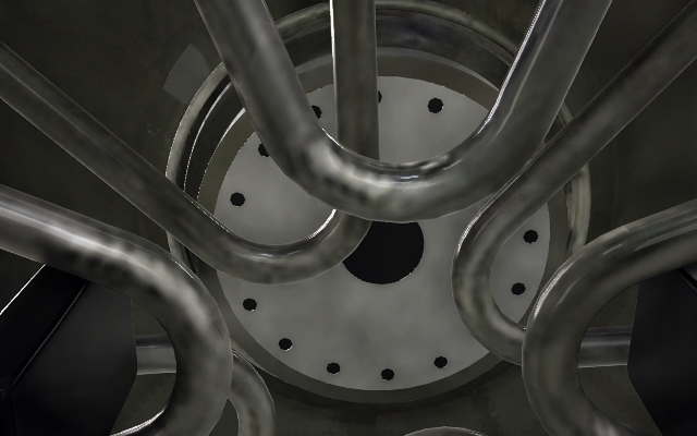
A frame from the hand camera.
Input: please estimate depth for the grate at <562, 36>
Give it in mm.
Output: Close to 77 mm.
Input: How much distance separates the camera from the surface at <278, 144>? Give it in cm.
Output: The surface at <278, 144> sits about 8.1 cm away.
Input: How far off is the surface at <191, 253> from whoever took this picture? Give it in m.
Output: The surface at <191, 253> sits about 0.176 m away.
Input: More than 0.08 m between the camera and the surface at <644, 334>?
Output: yes
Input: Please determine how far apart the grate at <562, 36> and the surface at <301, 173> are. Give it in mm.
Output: Approximately 30 mm.
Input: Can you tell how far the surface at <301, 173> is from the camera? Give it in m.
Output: It's about 0.082 m away.
